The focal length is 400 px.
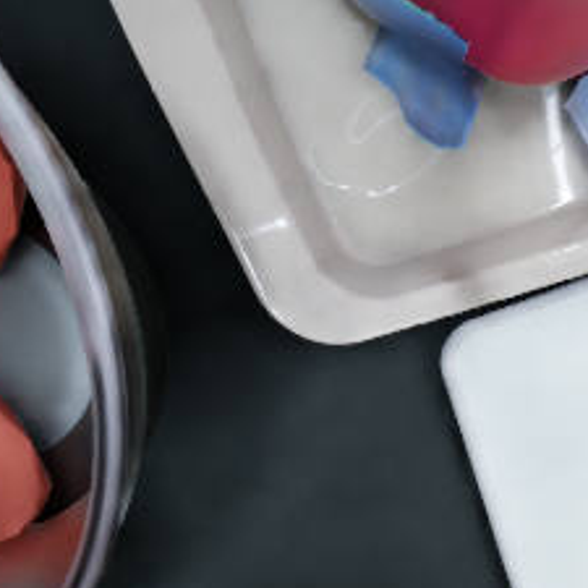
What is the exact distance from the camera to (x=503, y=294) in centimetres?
7.4

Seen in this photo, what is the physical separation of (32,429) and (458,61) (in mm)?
121

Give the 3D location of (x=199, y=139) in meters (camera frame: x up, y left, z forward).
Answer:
(0.023, 0.015, 0.084)

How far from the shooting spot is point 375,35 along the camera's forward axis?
0.09 m

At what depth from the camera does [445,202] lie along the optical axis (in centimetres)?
8.8

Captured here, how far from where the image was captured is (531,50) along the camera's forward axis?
7.0cm

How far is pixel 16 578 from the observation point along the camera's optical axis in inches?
2.81

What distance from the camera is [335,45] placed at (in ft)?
0.31

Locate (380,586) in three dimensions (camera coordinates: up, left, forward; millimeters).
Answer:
(-80, -24, 85)

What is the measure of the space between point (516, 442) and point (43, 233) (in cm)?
11.6

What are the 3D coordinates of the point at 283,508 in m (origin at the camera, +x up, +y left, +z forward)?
(-0.057, 0.001, 0.090)

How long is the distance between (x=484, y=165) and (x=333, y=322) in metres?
0.05

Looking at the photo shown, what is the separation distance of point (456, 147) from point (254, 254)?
4.5cm

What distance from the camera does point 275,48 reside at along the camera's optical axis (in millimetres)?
95

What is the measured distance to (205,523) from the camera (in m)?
0.09

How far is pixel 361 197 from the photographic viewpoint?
0.297ft
